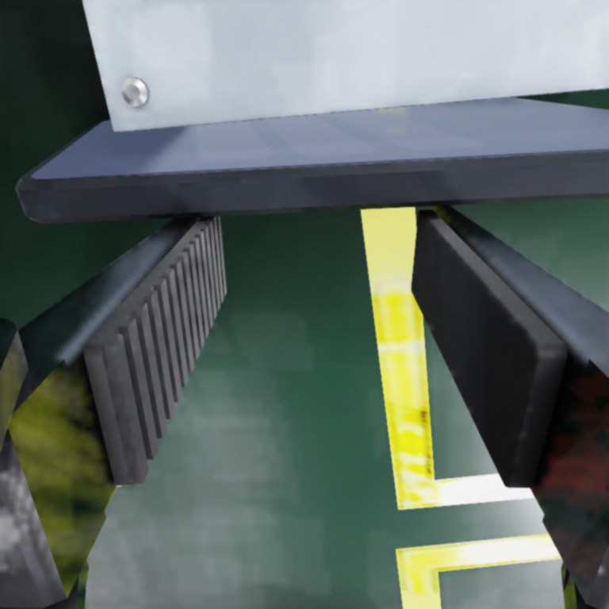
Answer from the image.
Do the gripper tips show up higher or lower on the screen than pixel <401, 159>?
lower
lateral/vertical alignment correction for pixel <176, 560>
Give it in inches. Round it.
left: 3 inches / down: 9 inches
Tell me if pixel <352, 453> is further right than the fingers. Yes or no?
yes
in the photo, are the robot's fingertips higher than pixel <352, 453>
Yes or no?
yes
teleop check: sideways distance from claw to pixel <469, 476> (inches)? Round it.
right: 3 inches
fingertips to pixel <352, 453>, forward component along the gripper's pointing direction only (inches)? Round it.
3 inches
